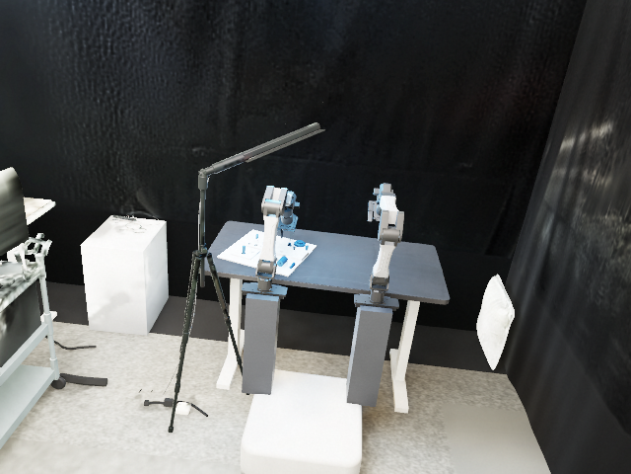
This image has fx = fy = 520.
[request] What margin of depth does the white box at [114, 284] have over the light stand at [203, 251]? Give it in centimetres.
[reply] It's 74 centimeters farther away.
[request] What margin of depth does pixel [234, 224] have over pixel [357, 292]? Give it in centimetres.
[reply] It's 53 centimeters farther away.
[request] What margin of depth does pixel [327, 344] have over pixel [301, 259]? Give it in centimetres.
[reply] It's 65 centimeters farther away.
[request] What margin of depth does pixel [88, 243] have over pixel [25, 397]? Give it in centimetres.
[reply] It's 53 centimeters farther away.
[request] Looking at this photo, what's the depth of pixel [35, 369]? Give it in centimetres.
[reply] 259 centimeters from the camera.
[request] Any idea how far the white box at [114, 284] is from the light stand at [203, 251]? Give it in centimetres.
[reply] Approximately 103 centimeters.
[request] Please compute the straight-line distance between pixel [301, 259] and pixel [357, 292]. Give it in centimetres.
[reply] Best guess: 35 centimeters.
